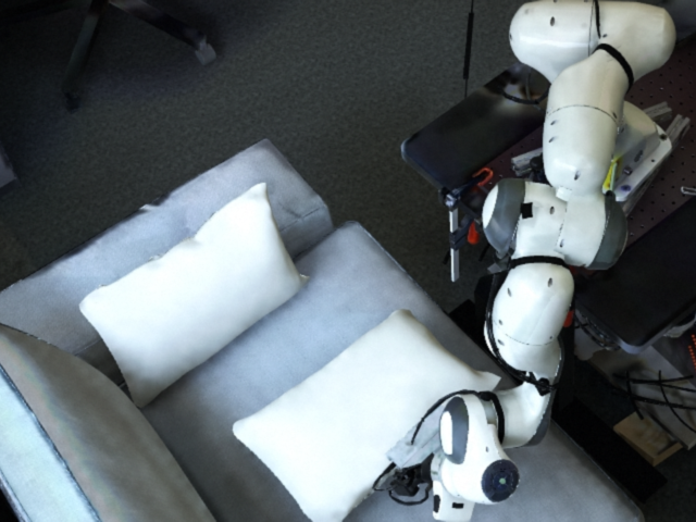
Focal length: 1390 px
Which one is closer up, the couch at pixel [50, 440] or the white cushion at pixel [191, 303]?
=> the couch
Check which of the surface at [76, 226] and the surface at [595, 54] is farther from the camera.
=> the surface at [76, 226]
What's the distance between the white cushion at pixel [191, 303] and the couch at pixel [50, 440]? A rough figure will do.
=> 0.5 m
How far into the scene is the surface at [156, 276], counting from the camera? A rough figure will do.
=> 2.6 m
I'd like the distance from the camera to the surface at [380, 14]. A rough figure will do.
=> 3.9 m
Taking 2 m as the threshold, is the surface at [209, 34] beyond it from the camera? (yes/no)
=> yes
